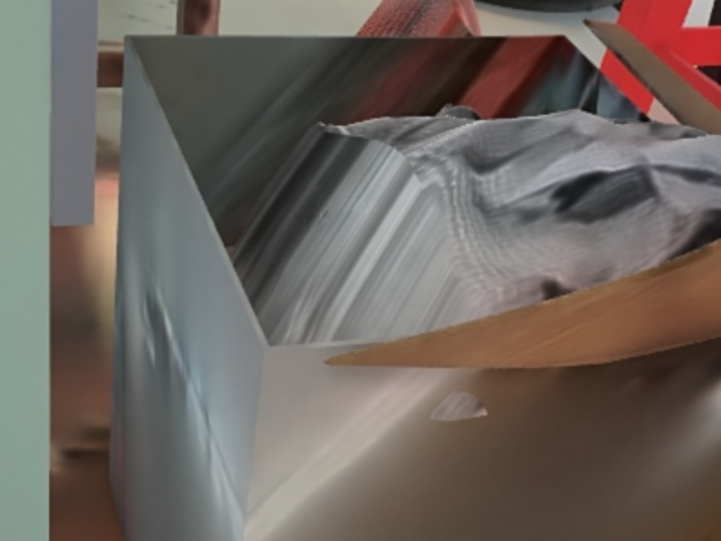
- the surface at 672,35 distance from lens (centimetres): 111.9
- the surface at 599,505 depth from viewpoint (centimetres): 63.2
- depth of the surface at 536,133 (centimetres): 68.2
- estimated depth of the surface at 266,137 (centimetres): 84.8
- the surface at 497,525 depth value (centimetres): 61.6
